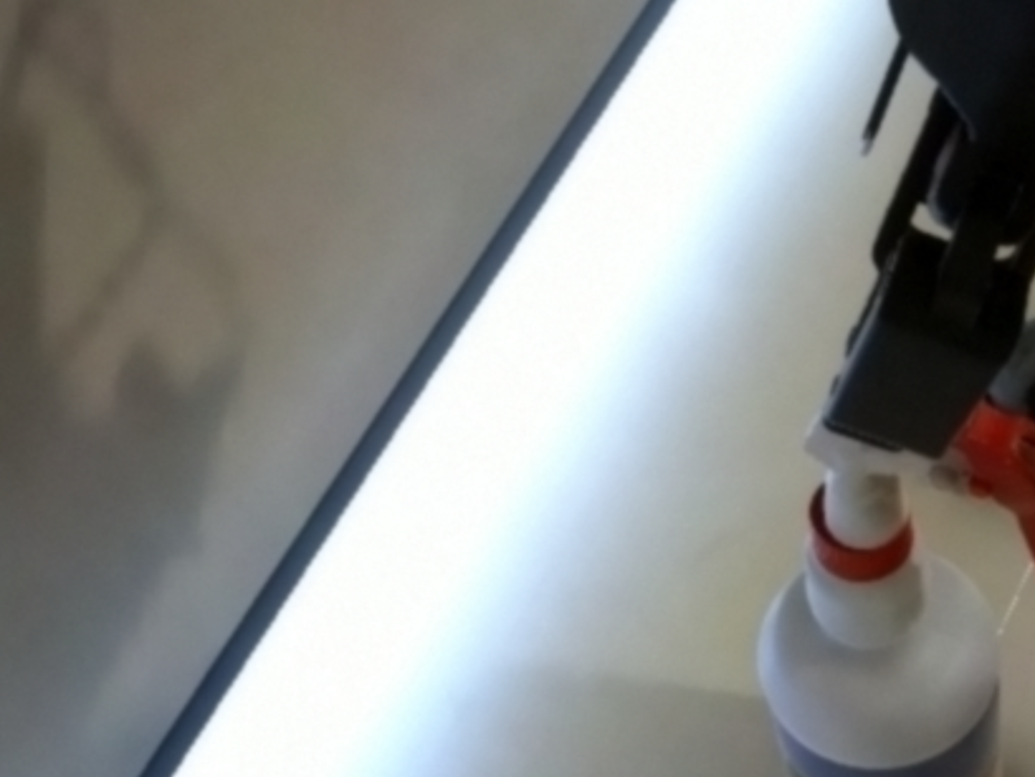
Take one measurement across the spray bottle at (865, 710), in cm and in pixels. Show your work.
Physical size ≈ 8.3 cm
Edges: (771, 712), (999, 708)
Apparent size = √((999 − 771)² + (712 − 708)²) = 228 px
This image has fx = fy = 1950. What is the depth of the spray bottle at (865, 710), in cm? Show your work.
Distance = focal length × physical size / apparent size = 1950 × 8.3 / 228 = 71.0 cm
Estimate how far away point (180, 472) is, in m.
0.794
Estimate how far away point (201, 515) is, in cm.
81.7
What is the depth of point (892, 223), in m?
0.418
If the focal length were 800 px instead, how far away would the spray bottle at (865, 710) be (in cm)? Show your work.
Distance = focal length × physical size / apparent size = 800 × 8.3 / 228 = 29.1 cm
